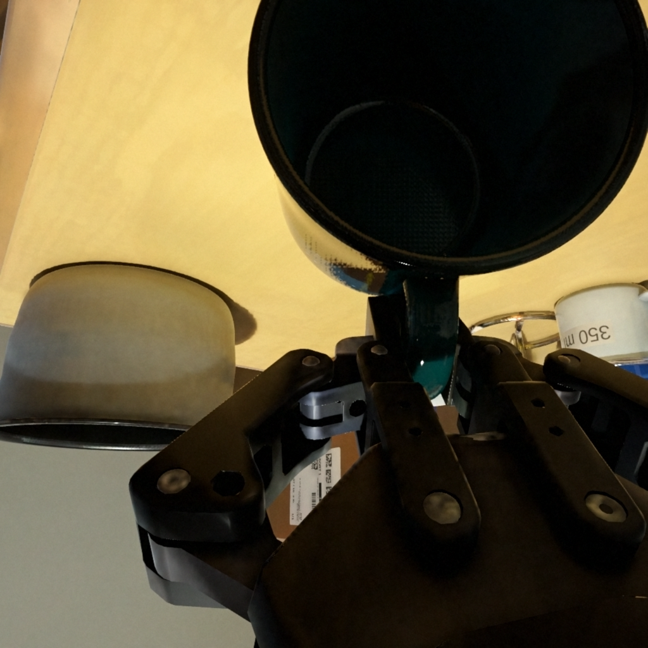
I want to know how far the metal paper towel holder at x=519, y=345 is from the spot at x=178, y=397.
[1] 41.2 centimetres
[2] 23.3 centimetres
1
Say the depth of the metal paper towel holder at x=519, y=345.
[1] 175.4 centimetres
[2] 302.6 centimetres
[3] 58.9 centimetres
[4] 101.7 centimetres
3
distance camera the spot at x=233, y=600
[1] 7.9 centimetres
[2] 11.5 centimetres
1
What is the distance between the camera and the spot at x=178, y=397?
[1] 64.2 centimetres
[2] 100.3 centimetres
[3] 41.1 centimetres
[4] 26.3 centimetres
3
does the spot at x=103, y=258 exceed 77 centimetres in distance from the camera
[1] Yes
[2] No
2
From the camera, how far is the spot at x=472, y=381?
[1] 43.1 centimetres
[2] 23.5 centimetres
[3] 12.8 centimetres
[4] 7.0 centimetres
3
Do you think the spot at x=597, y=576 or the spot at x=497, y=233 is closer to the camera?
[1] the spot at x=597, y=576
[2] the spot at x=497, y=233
1
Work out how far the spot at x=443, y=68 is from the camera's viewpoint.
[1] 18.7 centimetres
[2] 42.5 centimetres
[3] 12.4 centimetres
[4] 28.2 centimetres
1
